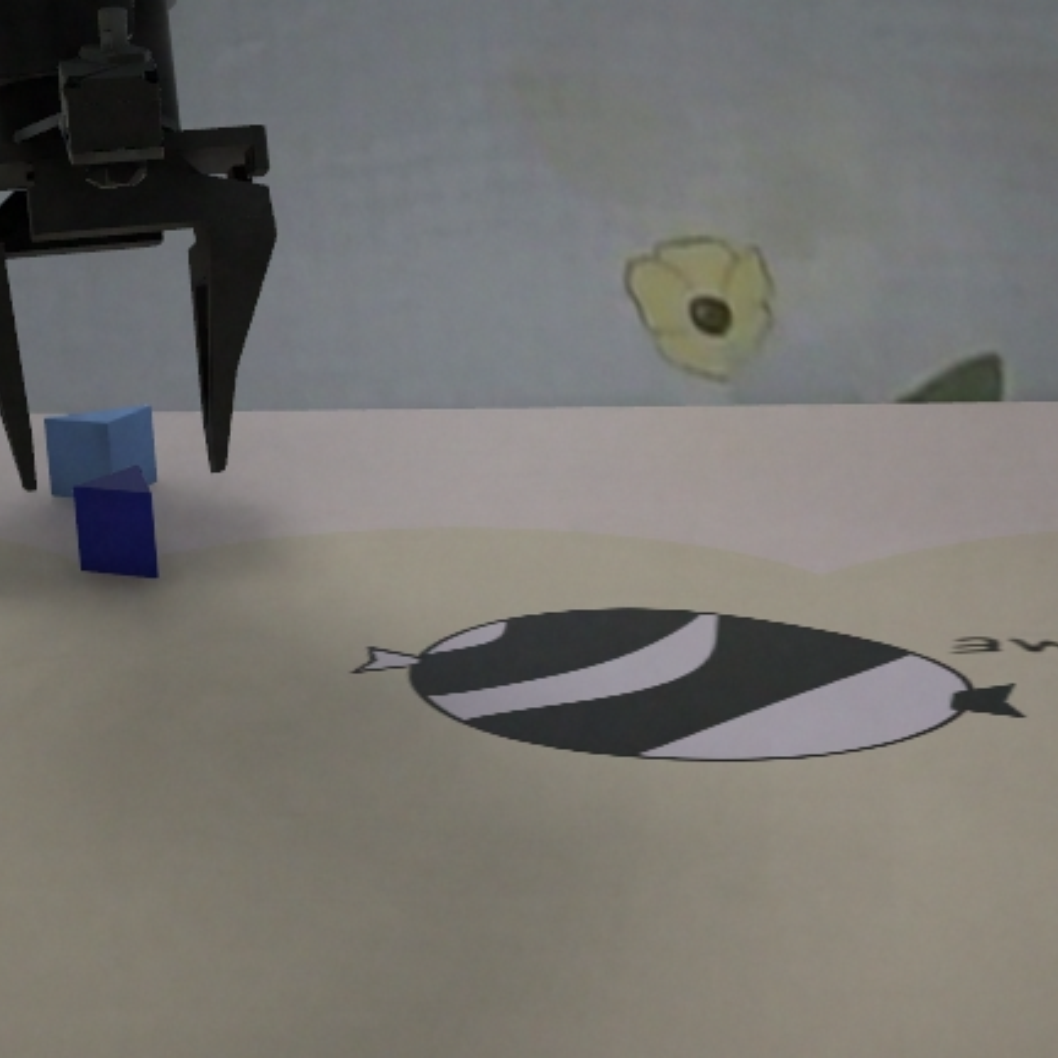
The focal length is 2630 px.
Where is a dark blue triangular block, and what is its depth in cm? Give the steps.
Position in the image: (101, 505)
Endpoints: (110, 472), (119, 575)
Apparent size = √((119 - 110)² + (575 - 472)²) = 103 px
Real size ≈ 3.3 cm
Distance from the camera = focal length · real size / apparent size = 2630 · 3.3 / 103 = 84.3 cm
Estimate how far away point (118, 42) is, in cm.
71.3
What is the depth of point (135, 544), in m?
0.810
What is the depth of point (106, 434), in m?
0.892
